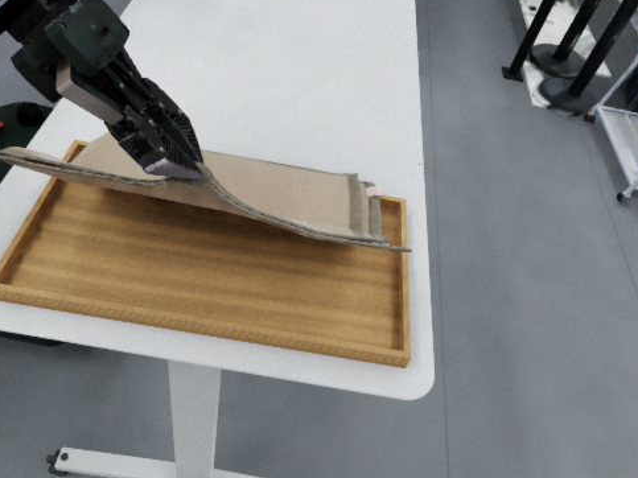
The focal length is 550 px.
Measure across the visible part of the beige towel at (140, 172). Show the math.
Real span ≈ 45.6 cm
Opposite edges: (1, 149), (381, 213)
Apparent span = √((381 - 1)² + (213 - 149)²) = 385 px
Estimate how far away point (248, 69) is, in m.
1.029
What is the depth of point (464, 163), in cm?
221.7
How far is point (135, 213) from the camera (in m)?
0.746
